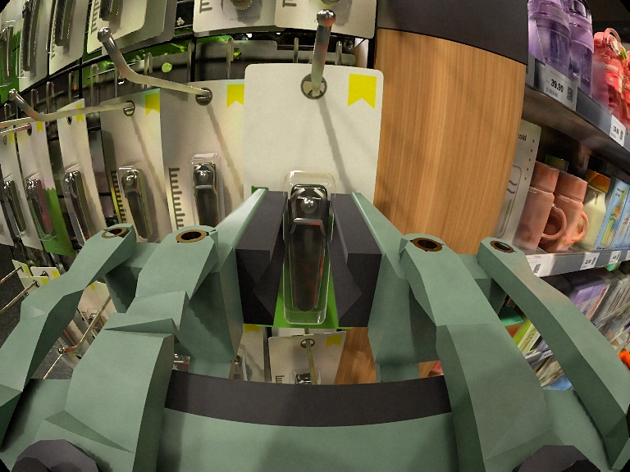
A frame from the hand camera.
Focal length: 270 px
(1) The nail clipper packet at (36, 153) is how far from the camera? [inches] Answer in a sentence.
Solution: The range from the camera to the nail clipper packet at (36, 153) is 4.6 inches.
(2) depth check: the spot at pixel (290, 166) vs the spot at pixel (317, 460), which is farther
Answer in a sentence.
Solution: In terms of distance to the camera, between the spot at pixel (290, 166) and the spot at pixel (317, 460) the larger belongs to the spot at pixel (290, 166).
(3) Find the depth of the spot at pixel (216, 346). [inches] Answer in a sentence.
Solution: The distance from the camera to the spot at pixel (216, 346) is 2.0 inches.
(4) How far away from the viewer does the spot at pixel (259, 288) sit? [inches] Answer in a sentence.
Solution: The image puts the spot at pixel (259, 288) at a depth of 2.5 inches.
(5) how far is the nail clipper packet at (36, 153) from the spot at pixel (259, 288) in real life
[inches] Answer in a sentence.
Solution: Going straight from the spot at pixel (259, 288) to the nail clipper packet at (36, 153) covers 8.7 inches.
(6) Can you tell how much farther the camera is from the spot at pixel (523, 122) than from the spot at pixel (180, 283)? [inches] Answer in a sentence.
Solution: Along the optical axis, the spot at pixel (523, 122) is offset behind the spot at pixel (180, 283) by 9.1 inches.
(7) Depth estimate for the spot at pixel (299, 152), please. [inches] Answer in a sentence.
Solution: The spot at pixel (299, 152) sits 3.8 inches from the camera.
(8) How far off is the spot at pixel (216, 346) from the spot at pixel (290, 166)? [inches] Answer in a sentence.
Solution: The distance separating the spot at pixel (290, 166) and the spot at pixel (216, 346) is roughly 2.8 inches.
